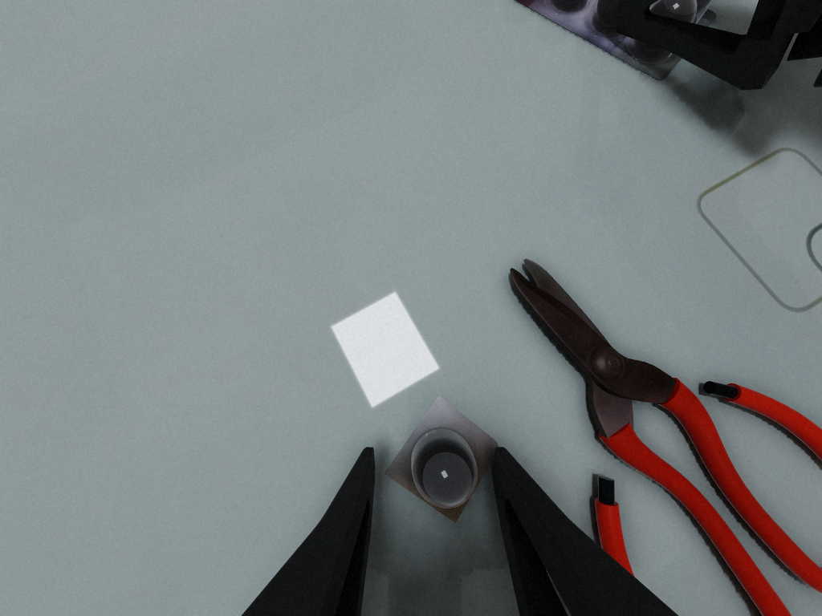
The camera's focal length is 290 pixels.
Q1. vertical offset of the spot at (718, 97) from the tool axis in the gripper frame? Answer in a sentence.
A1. For the arm to point straight at the spot at (718, 97), its up/down shift in the end effector's frame is 0.133 m up.

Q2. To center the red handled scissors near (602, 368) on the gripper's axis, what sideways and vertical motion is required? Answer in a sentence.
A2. That's 0.070 m to the right and 0.022 m up.

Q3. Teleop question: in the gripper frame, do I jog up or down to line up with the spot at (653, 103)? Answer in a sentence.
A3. To aim directly at the spot at (653, 103), the end effector must shift, in its own frame, up.

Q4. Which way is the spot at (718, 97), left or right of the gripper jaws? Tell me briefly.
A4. From what I can see, right.

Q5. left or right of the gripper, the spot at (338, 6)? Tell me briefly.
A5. Hmm, left.

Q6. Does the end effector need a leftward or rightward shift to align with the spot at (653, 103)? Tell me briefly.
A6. right

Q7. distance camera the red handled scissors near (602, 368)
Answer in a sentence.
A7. The red handled scissors near (602, 368) sit about 0.118 m away.

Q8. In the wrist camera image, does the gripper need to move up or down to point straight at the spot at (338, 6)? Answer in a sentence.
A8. Move the hand up.

